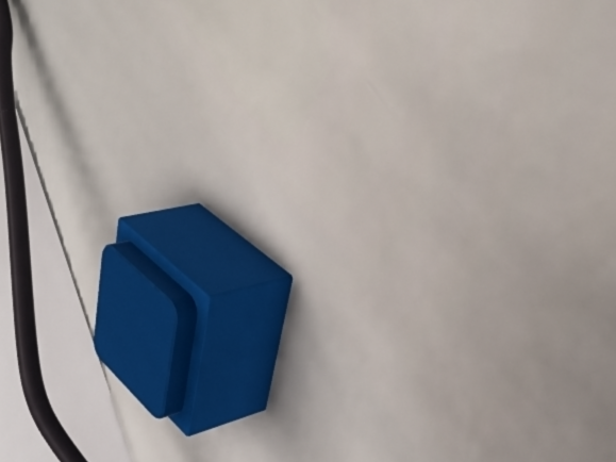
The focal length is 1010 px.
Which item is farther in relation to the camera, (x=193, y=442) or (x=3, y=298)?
(x=3, y=298)

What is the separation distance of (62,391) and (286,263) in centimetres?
11.3

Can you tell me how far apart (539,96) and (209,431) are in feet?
0.38

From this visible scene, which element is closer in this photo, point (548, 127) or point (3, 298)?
point (548, 127)

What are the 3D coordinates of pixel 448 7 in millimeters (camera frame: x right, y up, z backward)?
(20, 32, -150)

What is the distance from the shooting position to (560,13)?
0.14 meters

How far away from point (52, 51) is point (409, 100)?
11.9 centimetres

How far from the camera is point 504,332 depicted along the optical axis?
15.1 centimetres

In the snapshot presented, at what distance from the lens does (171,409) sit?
0.614 feet

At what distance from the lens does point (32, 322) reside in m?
0.22

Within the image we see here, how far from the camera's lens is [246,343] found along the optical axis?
7.39 inches

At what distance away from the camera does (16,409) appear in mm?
303

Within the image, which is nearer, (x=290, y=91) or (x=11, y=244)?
(x=290, y=91)

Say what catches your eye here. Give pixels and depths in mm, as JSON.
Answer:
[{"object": "black cable", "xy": [23, 266], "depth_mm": 221}, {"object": "blue block", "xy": [164, 284], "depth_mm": 182}]

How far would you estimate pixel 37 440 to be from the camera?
294mm

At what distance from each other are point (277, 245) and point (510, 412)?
5.8 cm

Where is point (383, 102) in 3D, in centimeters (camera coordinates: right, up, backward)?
(1.2, 2.0, -16.3)

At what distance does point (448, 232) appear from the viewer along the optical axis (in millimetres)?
157
